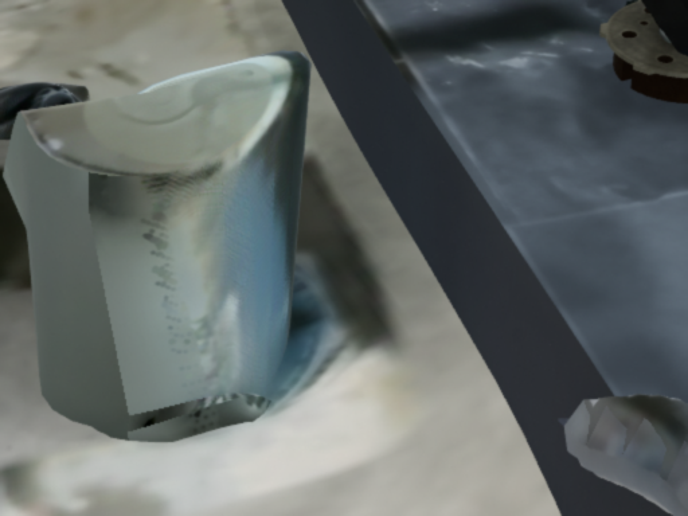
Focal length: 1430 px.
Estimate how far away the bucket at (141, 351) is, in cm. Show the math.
Physical span ~ 20.8 cm
Edge pixels: (150, 84), (212, 429)
Apparent span = sqrt((212 - 150)**2 + (429 - 84)**2) = 351 px
Distance from the camera = focal length * physical span / apparent span = 1430 * 20.8 / 351 = 84.7 cm
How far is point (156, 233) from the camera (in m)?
0.785
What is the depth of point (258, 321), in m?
0.856
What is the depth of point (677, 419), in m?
0.553
